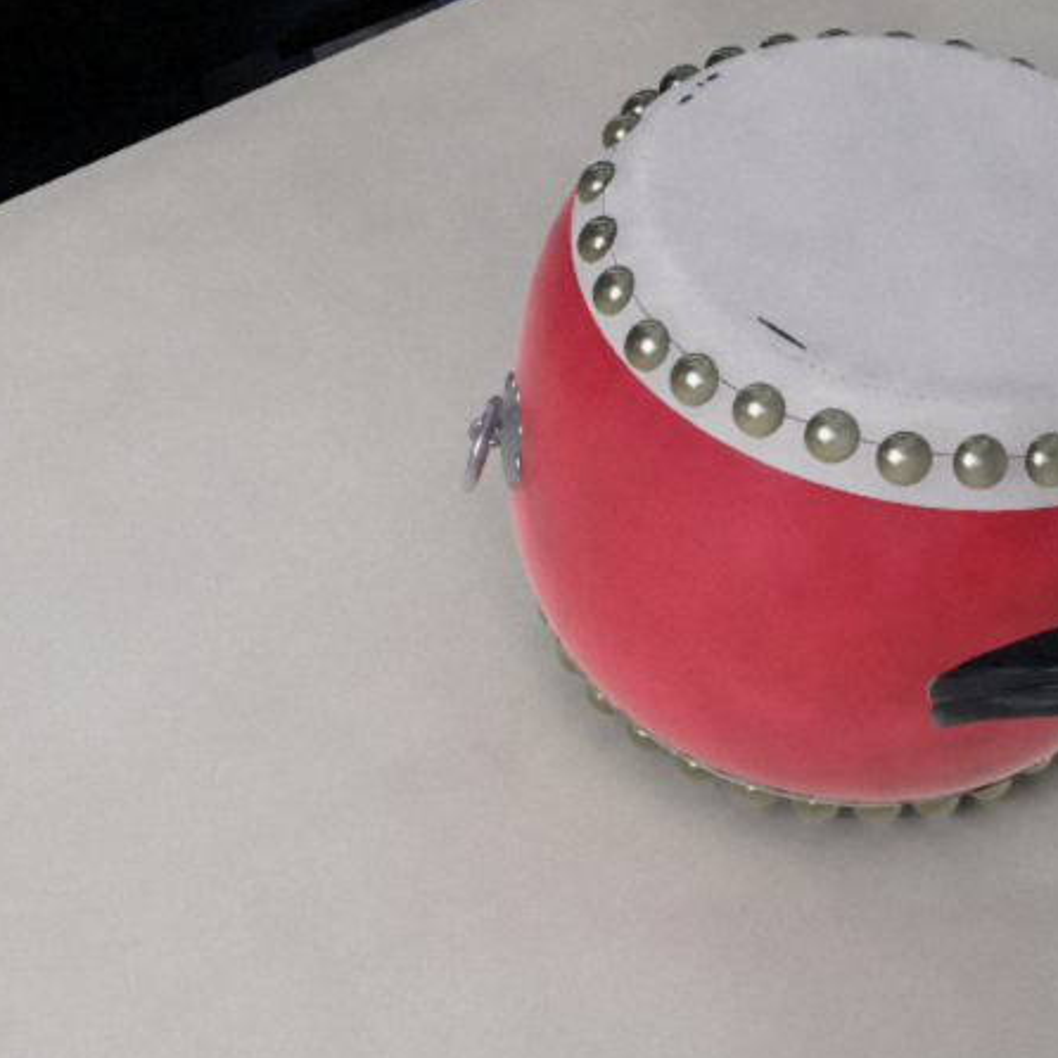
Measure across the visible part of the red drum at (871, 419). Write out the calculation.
Physical size ≈ 14.5 cm
Edge pixels: (727, 777), (1017, 57)
Apparent size = sqrt((1017 - 727)^2 + (777 - 57)^2) = 776 px
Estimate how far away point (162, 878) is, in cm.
39.9
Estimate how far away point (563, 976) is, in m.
0.392
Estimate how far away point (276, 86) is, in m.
0.567
